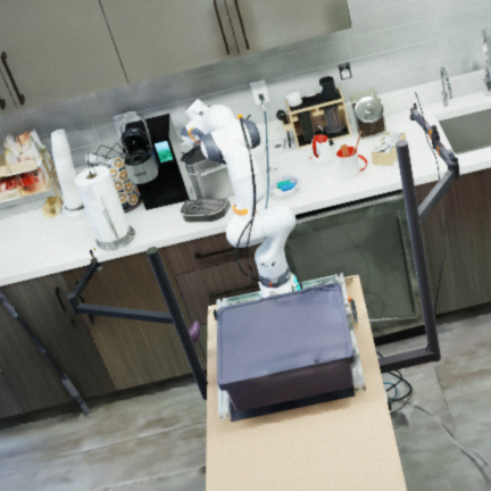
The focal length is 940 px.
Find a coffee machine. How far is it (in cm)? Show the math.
Pixel: (152, 151)
Edges: (144, 119), (165, 205)
Apparent span = √((165 - 144)² + (205 - 119)²) = 89 px
Physical span ≈ 40.4 cm
Depth = focal length · physical span / apparent span = 940 · 40.4 / 89 = 426.7 cm
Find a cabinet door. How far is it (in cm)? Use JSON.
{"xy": [63, 327], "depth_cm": 415.3}
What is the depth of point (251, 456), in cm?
299.5
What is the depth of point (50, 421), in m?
4.473
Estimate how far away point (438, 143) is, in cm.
326.9
